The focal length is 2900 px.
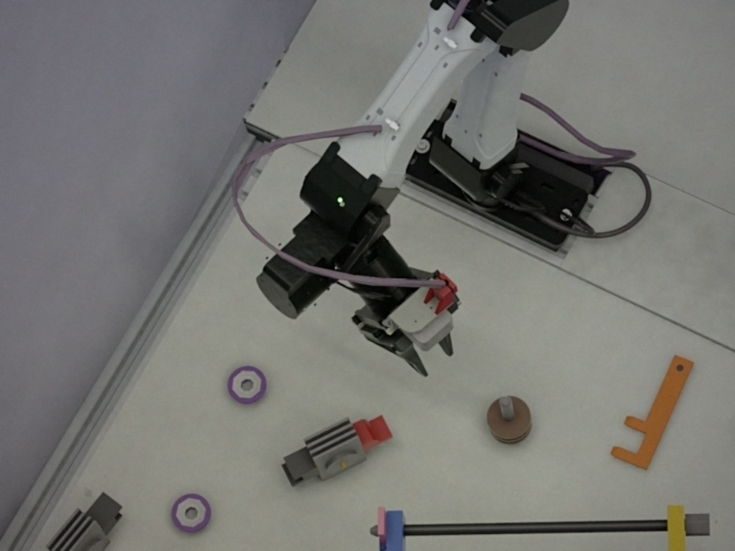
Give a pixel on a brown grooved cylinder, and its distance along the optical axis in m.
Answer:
(515, 413), 3.027 m

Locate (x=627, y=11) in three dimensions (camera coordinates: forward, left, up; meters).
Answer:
(3.200, -0.287, 0.291)

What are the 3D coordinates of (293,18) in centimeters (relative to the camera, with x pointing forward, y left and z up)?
(321.2, 8.2, 28.5)

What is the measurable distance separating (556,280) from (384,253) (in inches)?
12.45

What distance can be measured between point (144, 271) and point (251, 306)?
4.85 inches

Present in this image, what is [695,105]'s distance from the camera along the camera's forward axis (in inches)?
124.08

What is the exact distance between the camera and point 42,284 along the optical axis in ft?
9.526

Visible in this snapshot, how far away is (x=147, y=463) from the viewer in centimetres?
308.6

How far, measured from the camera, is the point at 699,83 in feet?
10.369

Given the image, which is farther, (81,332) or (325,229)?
(81,332)

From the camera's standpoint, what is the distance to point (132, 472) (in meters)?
3.085

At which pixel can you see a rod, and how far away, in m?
(447,528), 2.849 m

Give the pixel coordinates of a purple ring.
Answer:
(180, 517)

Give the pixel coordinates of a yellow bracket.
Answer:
(677, 528)

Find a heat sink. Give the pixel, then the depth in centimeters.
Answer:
(90, 536), 299.8 centimeters

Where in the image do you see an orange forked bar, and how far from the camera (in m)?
(654, 426), 3.033 m

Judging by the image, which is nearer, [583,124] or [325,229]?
[325,229]

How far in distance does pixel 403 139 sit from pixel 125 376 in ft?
1.835

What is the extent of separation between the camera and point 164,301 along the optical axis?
3.201m

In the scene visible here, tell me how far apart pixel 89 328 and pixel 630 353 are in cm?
57.3

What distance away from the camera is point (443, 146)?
2.979 meters

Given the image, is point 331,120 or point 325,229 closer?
point 325,229

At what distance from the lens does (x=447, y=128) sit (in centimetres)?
296.3
